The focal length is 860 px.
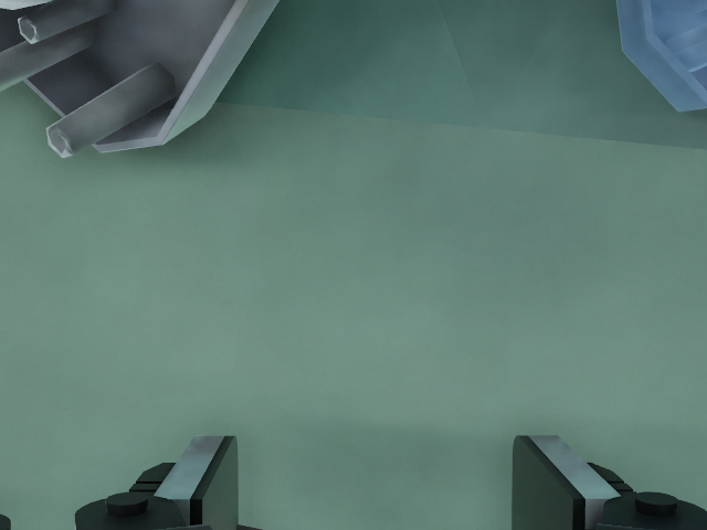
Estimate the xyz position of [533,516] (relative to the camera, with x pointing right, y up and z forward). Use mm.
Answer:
(28, -39, 133)

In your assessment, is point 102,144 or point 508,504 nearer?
point 102,144

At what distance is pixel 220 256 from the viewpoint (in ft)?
0.576

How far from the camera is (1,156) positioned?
17.4 centimetres

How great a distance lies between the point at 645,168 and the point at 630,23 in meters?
0.029

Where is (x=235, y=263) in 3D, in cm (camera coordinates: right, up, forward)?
(-2.4, 0.0, 17.6)

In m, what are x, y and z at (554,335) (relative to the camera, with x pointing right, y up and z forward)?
(0.041, -0.014, 0.176)

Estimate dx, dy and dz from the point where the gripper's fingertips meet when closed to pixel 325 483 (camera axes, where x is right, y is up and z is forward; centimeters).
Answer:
(-1.0, -0.6, 3.6)

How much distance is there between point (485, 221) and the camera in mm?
174

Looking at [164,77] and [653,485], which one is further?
[653,485]

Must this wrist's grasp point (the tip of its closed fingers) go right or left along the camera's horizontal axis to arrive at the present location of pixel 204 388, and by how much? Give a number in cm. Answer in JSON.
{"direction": "left", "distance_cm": 3.5}

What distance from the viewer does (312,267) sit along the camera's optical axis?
0.176 m

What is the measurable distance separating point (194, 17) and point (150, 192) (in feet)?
0.132

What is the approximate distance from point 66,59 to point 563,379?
118 millimetres

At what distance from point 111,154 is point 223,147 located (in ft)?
0.076

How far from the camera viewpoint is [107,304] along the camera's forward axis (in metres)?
0.177

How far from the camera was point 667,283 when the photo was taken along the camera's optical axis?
0.175m

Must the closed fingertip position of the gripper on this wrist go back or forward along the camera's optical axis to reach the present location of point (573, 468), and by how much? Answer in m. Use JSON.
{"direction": "back", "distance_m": 0.019}

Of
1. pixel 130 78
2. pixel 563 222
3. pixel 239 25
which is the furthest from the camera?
pixel 563 222

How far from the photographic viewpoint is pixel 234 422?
17.9cm

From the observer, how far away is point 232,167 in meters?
0.174

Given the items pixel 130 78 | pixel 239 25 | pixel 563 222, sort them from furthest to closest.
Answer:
pixel 563 222 > pixel 130 78 > pixel 239 25

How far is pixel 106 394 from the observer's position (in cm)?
17.8

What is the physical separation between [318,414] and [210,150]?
0.059 m

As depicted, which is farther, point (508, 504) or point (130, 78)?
point (508, 504)

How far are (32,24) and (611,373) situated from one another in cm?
12.8

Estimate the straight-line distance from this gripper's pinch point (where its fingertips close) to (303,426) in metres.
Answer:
0.038
